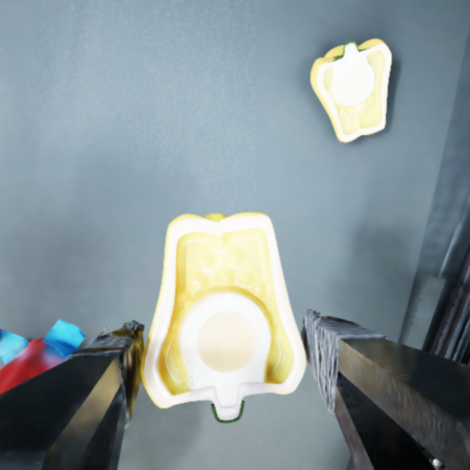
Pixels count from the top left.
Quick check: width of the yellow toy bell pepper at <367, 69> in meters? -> About 0.044 m.
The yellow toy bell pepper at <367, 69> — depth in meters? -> About 0.278 m.
